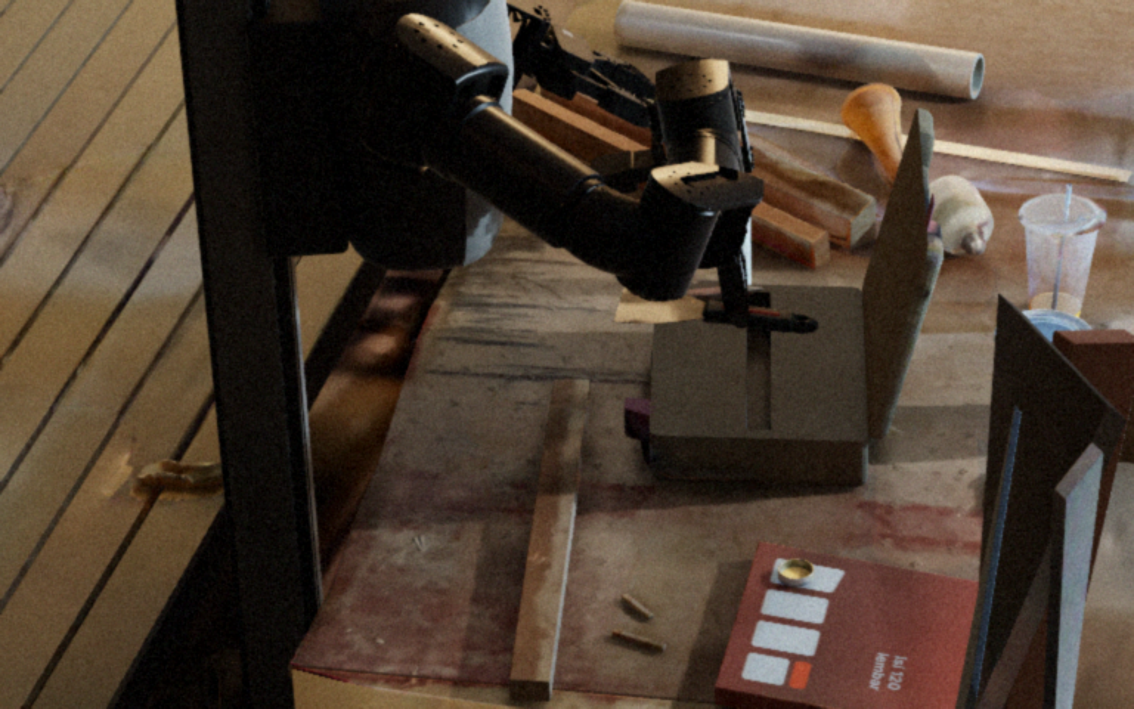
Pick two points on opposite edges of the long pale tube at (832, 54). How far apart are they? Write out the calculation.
Real size ≈ 50.6 cm
Edge pixels: (614, 21), (983, 77)
Size in the image = sqrt((983 - 614)^2 + (77 - 21)^2) = 373 px
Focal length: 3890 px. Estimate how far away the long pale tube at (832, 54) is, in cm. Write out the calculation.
Depth = focal length * real size / size in the image = 3890 * 50.6 / 373 = 527.7 cm
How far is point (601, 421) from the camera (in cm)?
440.5
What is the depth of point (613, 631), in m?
4.044
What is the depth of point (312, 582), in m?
4.387
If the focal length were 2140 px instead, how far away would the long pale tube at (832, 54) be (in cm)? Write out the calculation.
Depth = focal length * real size / size in the image = 2140 * 50.6 / 373 = 290.3 cm
